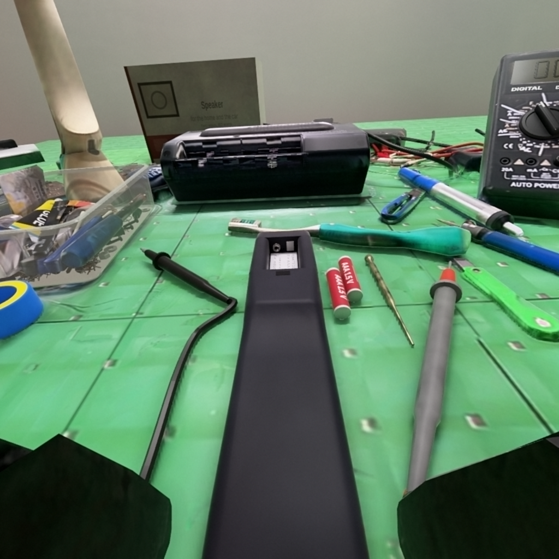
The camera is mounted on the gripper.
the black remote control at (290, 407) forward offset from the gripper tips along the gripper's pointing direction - 3.7cm
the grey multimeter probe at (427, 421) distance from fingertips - 6.6cm
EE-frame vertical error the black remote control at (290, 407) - 0.6cm up
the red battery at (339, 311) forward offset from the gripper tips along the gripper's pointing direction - 9.0cm
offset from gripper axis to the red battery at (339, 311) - 3.4cm right, 3.9cm up
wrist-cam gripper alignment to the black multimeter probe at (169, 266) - 8.2cm left, 6.8cm up
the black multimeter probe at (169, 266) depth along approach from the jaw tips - 13.5cm
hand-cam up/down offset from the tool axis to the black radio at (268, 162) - 18.8cm up
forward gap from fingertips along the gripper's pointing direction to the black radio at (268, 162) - 23.2cm
